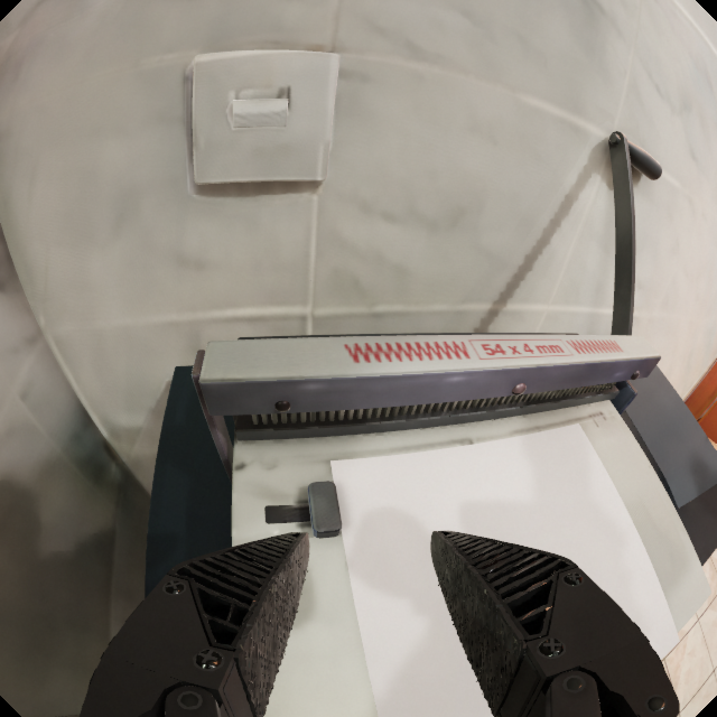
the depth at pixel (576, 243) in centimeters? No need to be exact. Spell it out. Thirty-seven centimetres.
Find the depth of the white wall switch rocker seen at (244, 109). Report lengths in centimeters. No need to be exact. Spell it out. Twenty-one centimetres.
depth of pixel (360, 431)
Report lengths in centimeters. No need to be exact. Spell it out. Twenty-two centimetres.
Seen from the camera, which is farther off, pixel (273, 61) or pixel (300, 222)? Pixel (300, 222).
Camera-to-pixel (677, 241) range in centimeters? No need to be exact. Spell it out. Thirty-nine centimetres.
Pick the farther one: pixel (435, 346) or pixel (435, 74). Pixel (435, 74).
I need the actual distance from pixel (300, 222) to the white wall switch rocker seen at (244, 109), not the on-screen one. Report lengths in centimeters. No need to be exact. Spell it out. Twelve centimetres.
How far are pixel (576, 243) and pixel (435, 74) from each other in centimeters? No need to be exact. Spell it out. Twenty-eight centimetres.
